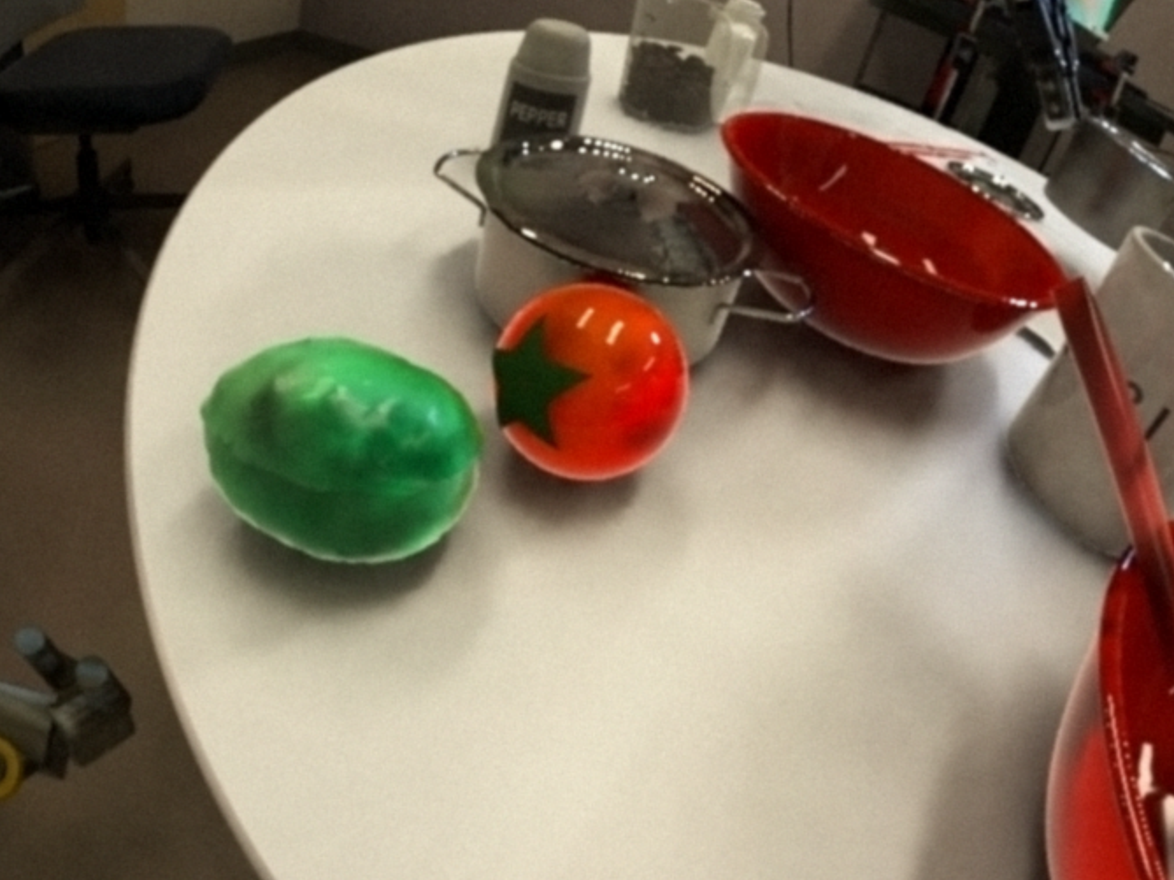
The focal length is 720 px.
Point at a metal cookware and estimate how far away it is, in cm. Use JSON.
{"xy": [702, 225], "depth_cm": 23.6}
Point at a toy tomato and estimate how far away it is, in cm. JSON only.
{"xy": [569, 411], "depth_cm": 15.6}
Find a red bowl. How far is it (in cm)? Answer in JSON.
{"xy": [804, 215], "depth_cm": 22.8}
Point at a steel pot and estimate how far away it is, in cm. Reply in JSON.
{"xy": [1109, 208], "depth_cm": 41.1}
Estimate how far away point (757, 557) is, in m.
0.181
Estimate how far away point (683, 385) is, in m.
0.172
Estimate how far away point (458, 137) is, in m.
0.342
